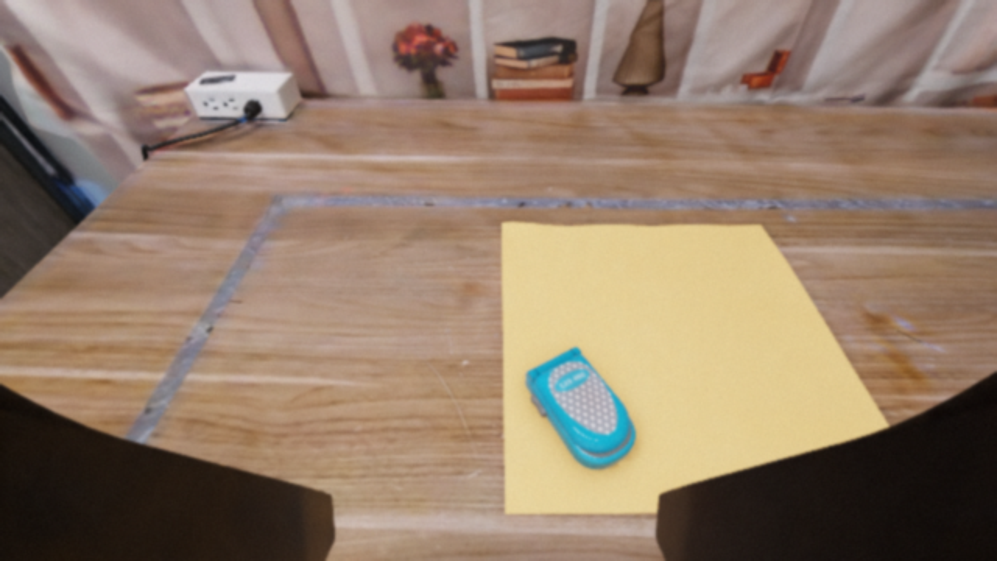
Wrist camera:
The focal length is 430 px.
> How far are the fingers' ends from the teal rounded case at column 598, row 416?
9.3 inches
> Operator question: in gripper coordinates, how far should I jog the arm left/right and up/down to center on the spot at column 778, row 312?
right 10.6 inches / down 1.6 inches
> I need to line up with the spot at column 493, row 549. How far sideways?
left 0.1 inches
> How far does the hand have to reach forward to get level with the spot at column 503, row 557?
6.3 inches
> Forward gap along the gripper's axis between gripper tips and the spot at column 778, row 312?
12.6 inches
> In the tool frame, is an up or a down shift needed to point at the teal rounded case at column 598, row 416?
down
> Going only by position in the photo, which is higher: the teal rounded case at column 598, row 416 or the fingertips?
the teal rounded case at column 598, row 416
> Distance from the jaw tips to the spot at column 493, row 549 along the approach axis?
6.4 inches
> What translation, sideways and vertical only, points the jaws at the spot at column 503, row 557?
right 0.2 inches / down 6.4 inches
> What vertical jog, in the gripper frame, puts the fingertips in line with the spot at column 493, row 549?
down 6.3 inches
